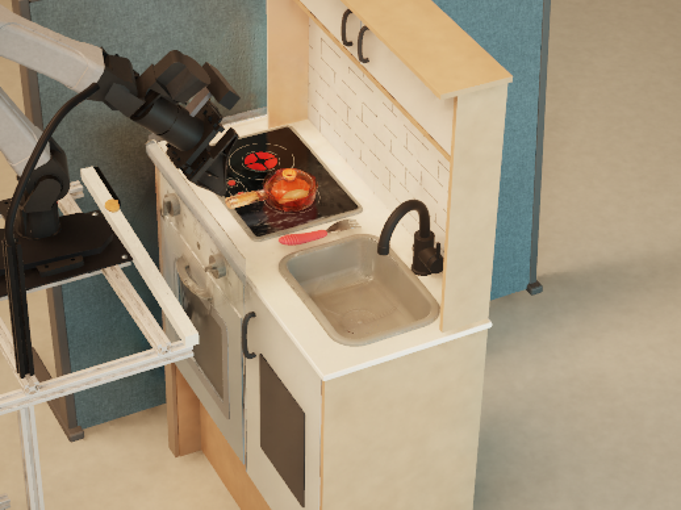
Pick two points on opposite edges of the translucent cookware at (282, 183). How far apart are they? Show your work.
Actual span ~ 8.3 cm
Endpoints: (262, 183), (315, 183)
Span in pixels = 315 - 262 = 53 px
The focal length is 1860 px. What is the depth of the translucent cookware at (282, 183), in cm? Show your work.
Depth = focal length * actual span / span in pixels = 1860 * 8.3 / 53 = 291.3 cm
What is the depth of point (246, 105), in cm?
335.2
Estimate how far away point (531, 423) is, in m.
3.62
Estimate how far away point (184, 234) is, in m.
3.08
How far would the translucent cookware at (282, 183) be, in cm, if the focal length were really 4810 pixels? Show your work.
Depth = focal length * actual span / span in pixels = 4810 * 8.3 / 53 = 753.3 cm
